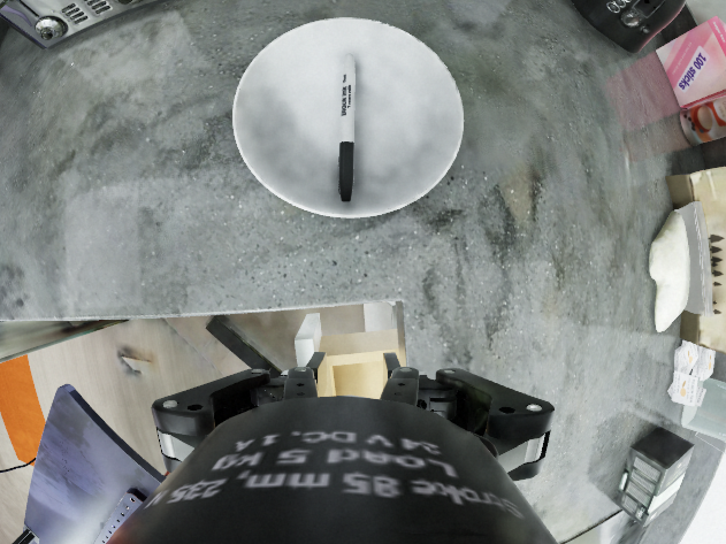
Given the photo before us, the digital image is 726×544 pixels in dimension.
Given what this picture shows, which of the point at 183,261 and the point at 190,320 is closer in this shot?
the point at 183,261

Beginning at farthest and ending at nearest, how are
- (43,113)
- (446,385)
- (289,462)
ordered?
1. (43,113)
2. (446,385)
3. (289,462)

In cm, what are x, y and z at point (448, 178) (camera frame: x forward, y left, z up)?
(28.2, -7.9, 8.7)

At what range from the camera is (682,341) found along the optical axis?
32.3 cm

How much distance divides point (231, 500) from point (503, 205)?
1.037 feet

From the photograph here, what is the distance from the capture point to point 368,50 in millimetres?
235

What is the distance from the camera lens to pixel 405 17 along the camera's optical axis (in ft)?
0.893

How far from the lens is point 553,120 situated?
0.957ft

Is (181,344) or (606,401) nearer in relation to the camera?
(606,401)

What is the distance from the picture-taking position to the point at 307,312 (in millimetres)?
1131

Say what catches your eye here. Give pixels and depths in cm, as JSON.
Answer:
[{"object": "marker", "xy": [348, 69], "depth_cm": 23.6}, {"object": "canister", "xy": [692, 122], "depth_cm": 29.4}, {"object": "black tea box", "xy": [648, 481], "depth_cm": 26.8}]

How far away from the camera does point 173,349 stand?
42.73 inches

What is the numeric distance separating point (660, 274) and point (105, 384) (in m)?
1.806

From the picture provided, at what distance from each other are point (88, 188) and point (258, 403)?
1.034ft

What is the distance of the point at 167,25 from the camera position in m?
0.246

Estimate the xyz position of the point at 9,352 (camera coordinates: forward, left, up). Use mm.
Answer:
(338, 702, -159)

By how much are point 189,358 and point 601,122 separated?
1370 millimetres

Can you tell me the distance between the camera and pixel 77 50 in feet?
0.758
